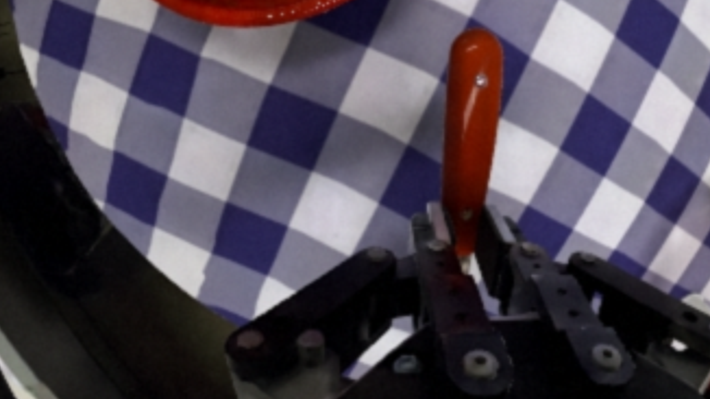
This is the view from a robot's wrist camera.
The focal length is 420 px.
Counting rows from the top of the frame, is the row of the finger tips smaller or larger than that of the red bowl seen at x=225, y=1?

The row number is larger for the finger tips.

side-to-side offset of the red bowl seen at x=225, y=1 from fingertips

About 105 millimetres to the left.

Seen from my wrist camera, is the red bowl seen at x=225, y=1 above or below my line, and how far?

The red bowl seen at x=225, y=1 is 95 millimetres up.

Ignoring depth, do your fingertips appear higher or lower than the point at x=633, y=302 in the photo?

In the photo, the fingertips appear higher than the point at x=633, y=302.

